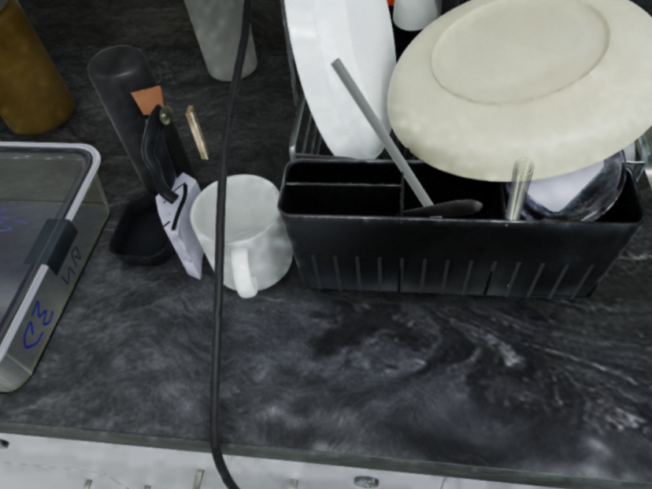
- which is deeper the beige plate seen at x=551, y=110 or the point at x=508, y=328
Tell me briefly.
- The point at x=508, y=328, by depth.
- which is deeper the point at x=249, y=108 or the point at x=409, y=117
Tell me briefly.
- The point at x=249, y=108, by depth.
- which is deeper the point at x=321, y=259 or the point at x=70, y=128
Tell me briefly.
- The point at x=70, y=128, by depth.
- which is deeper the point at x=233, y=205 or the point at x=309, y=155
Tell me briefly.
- The point at x=233, y=205, by depth.
